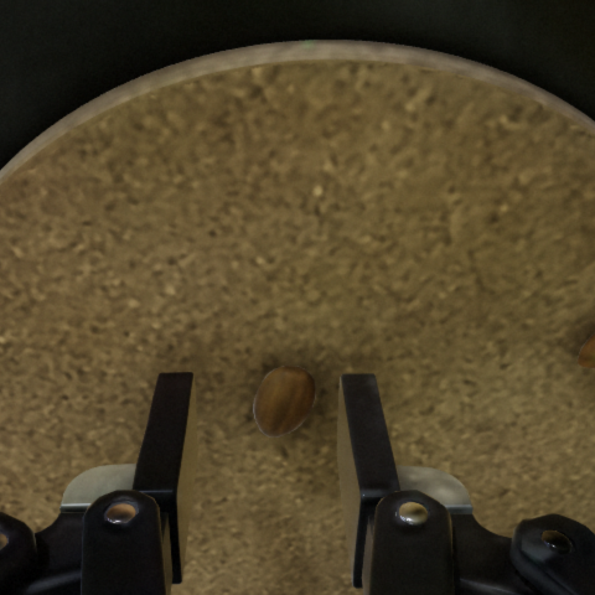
Along the tool axis, the nut located at (x=273, y=412) sits beyond the tool tip by 0.007 m.
Going by the hand-eye camera, the hand must shift toward the point at (x=446, y=105) up.
Aiming the end effector at the point at (x=48, y=247) requires, in the camera image, a move up.
In the gripper's forward direction, the gap from the tips to the point at (x=446, y=105) measures 0.006 m.
The axial distance from the jaws to the point at (x=48, y=247) is 0.009 m.
Looking through the wrist camera, the vertical separation between the gripper's forward line and the nut located at (x=273, y=412) is 0.006 m down.
